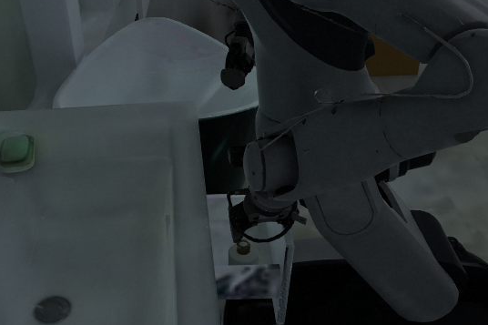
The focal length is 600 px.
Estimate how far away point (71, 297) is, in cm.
113.9
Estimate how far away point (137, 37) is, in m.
2.750
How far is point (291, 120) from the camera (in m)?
0.824
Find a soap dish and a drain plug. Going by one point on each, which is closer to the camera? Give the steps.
Soap dish: pixel (14, 167), depth ≈ 126.8 cm
Drain plug: pixel (61, 308), depth ≈ 111.4 cm
Comparison: 111.4 < 126.8
Closer to the camera: drain plug
